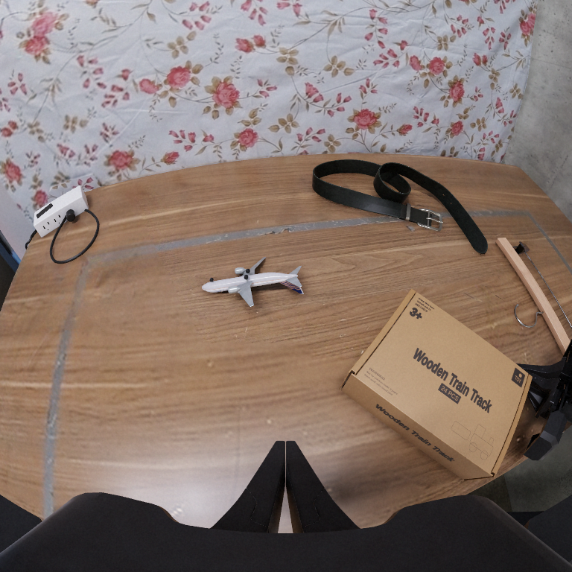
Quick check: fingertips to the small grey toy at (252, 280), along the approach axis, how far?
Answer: 29 centimetres
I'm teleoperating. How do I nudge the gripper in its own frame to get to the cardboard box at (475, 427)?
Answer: Right: 20 centimetres; down: 10 centimetres; forward: 10 centimetres
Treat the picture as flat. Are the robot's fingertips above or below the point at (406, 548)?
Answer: Above
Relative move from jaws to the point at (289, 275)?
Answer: Right: 1 centimetre; up: 2 centimetres; forward: 29 centimetres
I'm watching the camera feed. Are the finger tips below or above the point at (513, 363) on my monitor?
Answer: Below
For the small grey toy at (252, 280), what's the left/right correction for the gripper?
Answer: Left: 4 centimetres
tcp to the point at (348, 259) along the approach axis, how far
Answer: 36 centimetres
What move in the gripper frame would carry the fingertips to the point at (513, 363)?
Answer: Right: 28 centimetres; down: 6 centimetres; forward: 15 centimetres
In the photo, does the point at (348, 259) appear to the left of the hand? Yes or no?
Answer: No
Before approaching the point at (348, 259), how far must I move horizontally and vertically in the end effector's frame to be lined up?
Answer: Right: 10 centimetres; up: 3 centimetres
